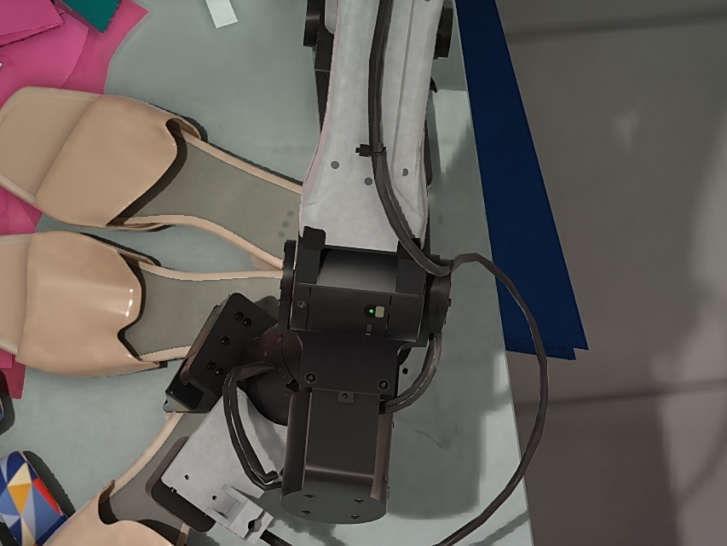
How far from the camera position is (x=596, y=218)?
6.826ft

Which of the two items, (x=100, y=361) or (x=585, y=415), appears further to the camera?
(x=585, y=415)

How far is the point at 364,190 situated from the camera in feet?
3.110

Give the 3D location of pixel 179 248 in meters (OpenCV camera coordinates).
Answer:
(-0.121, -0.016, 1.281)

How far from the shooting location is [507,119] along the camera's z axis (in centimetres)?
204.9

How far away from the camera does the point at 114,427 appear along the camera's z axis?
4.115 feet

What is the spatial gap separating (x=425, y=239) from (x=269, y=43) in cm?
37.4

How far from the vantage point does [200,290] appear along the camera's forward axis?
1.235 meters

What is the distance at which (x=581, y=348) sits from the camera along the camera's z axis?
6.578 feet

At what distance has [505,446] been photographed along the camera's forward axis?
1267 millimetres

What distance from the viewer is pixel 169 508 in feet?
3.587

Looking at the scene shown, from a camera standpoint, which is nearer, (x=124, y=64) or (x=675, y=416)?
(x=124, y=64)

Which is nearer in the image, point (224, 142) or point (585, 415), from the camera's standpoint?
point (224, 142)

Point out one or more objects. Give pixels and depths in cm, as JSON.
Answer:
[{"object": "loose paper tag", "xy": [227, 14], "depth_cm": 131.4}]

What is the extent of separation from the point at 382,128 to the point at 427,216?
59 millimetres

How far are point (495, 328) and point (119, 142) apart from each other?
274 millimetres

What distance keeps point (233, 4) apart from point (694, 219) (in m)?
0.896

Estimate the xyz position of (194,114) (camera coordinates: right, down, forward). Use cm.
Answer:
(-11.3, -10.5, 130.0)
